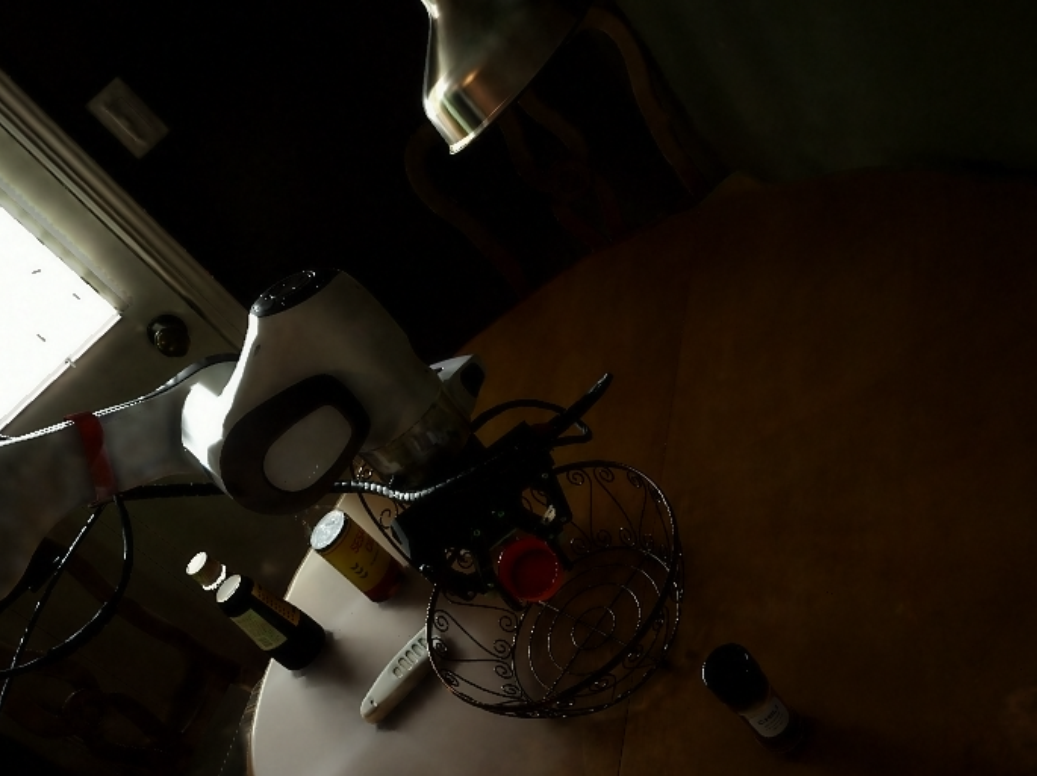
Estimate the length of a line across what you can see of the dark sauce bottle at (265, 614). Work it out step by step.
Real size ≈ 6.0 cm
Opposite edges: (249, 635), (280, 597)
Size in pixels = √((280 − 249)² + (635 − 597)²) = 49 px
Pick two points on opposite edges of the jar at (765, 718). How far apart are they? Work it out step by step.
Real size ≈ 4.0 cm
Opposite edges: (751, 731), (785, 702)
Size in pixels = √((785 − 751)² + (731 − 702)²) = 45 px
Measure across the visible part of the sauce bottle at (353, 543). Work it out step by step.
Real size ≈ 5.9 cm
Opposite edges: (333, 566), (365, 531)
Size in pixels = √((365 − 333)² + (566 − 531)²) = 47 px
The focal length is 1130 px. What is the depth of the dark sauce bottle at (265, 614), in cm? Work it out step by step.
Distance from the camera = focal length × real size / size in pixels = 1130 × 6.0 / 49 = 138.4 cm
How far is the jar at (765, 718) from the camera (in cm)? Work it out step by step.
Distance from the camera = focal length × real size / size in pixels = 1130 × 4.0 / 45 = 100.4 cm
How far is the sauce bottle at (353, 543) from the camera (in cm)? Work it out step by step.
Distance from the camera = focal length × real size / size in pixels = 1130 × 5.9 / 47 = 141.9 cm
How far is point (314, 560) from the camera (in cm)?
163.9
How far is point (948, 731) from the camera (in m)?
0.958
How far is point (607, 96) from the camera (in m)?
2.256
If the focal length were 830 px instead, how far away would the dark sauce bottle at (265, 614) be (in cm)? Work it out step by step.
Distance from the camera = focal length × real size / size in pixels = 830 × 6.0 / 49 = 101.6 cm
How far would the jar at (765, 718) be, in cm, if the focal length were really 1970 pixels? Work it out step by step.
Distance from the camera = focal length × real size / size in pixels = 1970 × 4.0 / 45 = 175.1 cm
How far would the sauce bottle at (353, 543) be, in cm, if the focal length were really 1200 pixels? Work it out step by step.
Distance from the camera = focal length × real size / size in pixels = 1200 × 5.9 / 47 = 150.6 cm
